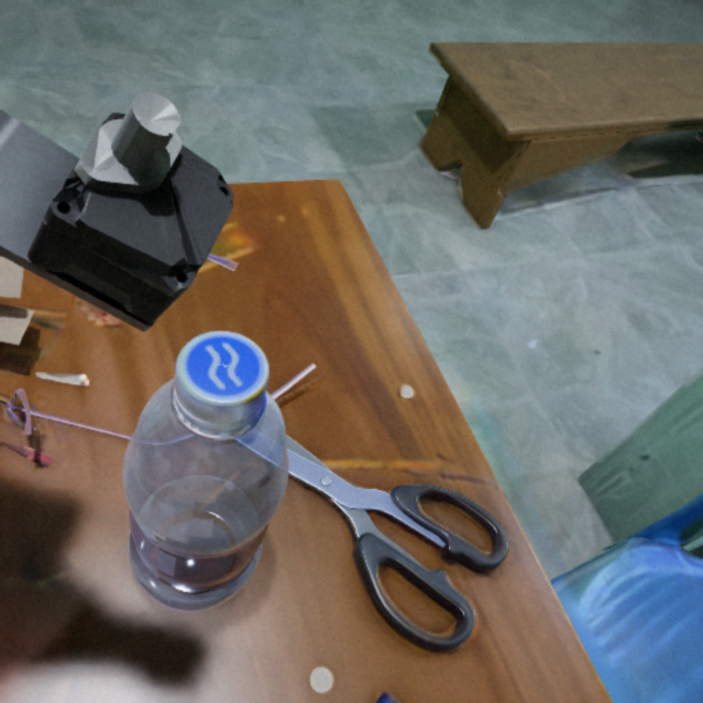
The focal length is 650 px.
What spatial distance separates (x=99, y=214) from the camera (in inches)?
4.09

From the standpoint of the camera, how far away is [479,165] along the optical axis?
5.977 ft

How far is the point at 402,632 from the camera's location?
336 mm

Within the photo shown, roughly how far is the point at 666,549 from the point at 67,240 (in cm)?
90.1

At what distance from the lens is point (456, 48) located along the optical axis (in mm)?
1761

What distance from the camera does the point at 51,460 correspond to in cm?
34.6

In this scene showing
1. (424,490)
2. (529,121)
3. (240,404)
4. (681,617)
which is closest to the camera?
(240,404)

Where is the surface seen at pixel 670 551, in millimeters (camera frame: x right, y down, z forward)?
(409, 256, 839)

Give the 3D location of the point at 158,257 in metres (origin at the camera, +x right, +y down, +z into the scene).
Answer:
(-0.032, -0.015, 0.108)

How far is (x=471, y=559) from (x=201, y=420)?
0.709ft

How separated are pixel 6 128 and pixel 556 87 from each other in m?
1.883

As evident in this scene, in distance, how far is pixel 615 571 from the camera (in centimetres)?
80.9

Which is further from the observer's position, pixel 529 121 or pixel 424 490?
pixel 529 121

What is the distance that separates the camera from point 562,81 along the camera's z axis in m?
1.795

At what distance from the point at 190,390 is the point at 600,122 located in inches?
69.51

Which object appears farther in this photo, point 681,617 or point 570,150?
point 570,150

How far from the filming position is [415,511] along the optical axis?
375mm
